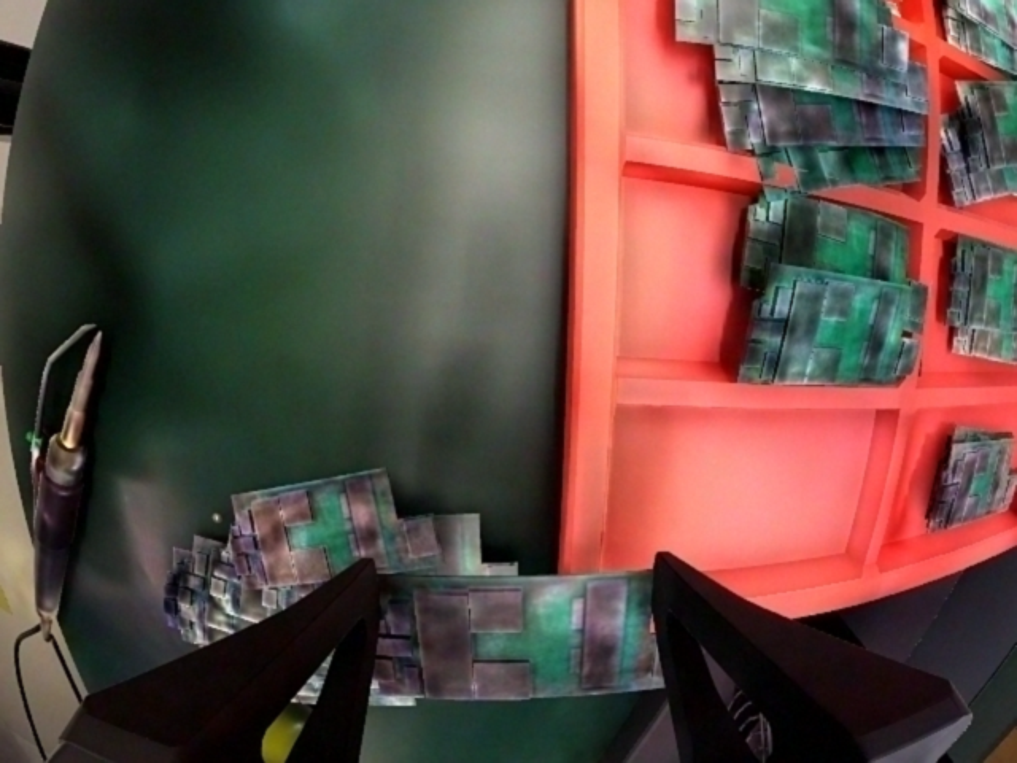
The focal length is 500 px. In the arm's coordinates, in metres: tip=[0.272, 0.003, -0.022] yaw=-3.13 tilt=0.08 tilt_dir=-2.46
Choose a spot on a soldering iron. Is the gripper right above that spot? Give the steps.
Soldering iron: pixel (53, 493)
Where the gripper would land: (500, 456)
Error right in the picture ≈ -0.190 m
Error up in the picture ≈ -0.007 m
Picture right, in the arm's axes = (cos(yaw), sin(yaw)) = (cos(-3.13), sin(-3.13)) = (-1.000, -0.012)
Picture up, in the arm's axes = (-sin(yaw), cos(yaw)) = (0.012, -1.000)
Move = error right × picture right + error up × picture up = -0.190 × (-1.000, -0.012) + (-0.007) × (0.012, -1.000) = (0.190, 0.009) m
New position = tip + move = (0.272, 0.003) + (0.190, 0.009) = (0.462, 0.012) m
Length of the move = √(0.190² + 0.009²) = 0.190 m
Lined up (within 0.02 m)? 0.190 ≥ 0.02, so no
